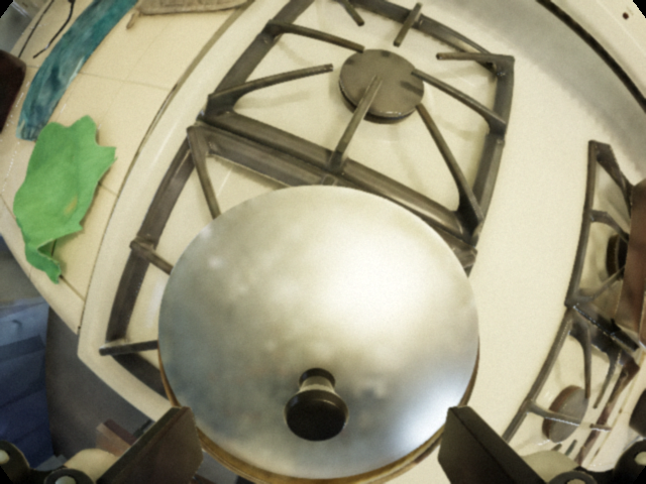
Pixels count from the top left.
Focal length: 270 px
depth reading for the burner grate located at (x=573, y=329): 18.7 cm
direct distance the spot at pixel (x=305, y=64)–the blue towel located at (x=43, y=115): 36.8 cm
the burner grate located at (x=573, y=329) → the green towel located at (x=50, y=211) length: 54.1 cm
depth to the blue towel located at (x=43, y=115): 19.8 cm
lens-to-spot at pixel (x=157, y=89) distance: 20.3 cm
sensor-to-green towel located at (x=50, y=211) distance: 16.6 cm
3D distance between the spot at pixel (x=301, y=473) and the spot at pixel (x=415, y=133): 28.1 cm
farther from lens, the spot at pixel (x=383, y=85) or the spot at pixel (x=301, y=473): The spot at pixel (x=383, y=85)
